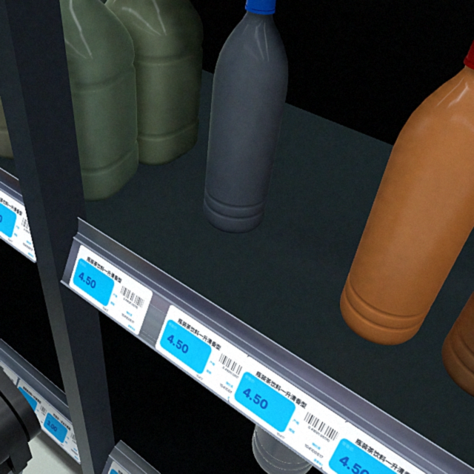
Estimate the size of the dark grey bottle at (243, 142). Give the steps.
Real span ≈ 17.7 cm
Edges: (233, 233), (258, 14)
Span in the image = √((258 - 233)² + (233 - 14)²) = 220 px
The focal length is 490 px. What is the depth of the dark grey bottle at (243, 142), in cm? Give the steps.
Distance = focal length × real span / span in the image = 490 × 17.7 / 220 = 39.4 cm
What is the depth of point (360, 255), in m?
0.337
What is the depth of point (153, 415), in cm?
69.5
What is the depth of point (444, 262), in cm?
30.5
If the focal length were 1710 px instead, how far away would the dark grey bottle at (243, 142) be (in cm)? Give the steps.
Distance = focal length × real span / span in the image = 1710 × 17.7 / 220 = 137.6 cm
